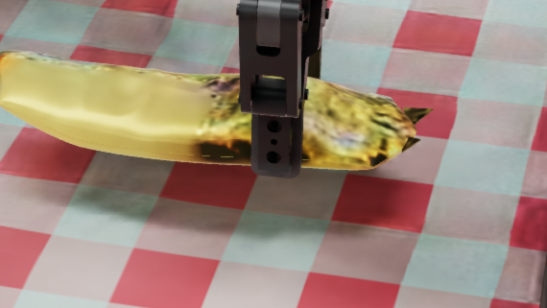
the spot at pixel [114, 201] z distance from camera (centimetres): 90.0
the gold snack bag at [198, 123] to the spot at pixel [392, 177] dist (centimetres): 10.6
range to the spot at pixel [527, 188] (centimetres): 91.2
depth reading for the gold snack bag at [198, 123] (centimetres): 86.8
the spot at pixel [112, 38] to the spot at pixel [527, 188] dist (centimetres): 24.4
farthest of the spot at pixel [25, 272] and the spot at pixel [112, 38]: spot at pixel [112, 38]
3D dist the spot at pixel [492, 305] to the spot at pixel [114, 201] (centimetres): 18.4
